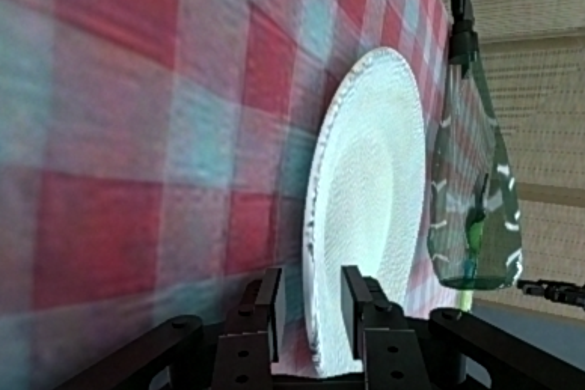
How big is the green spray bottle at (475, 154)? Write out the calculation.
Physical span ~ 24.1 cm
Edges: (475, 51), (475, 290)
Span in pixels = 290 - 51 = 239 px
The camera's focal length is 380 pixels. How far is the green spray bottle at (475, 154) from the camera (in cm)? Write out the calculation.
Distance from the camera = focal length * physical span / span in pixels = 380 * 24.1 / 239 = 38.3 cm
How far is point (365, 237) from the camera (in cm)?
25.6
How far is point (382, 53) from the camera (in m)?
0.194
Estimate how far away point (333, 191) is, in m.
0.202
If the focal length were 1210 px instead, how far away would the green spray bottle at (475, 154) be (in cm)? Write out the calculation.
Distance from the camera = focal length * physical span / span in pixels = 1210 * 24.1 / 239 = 122.0 cm
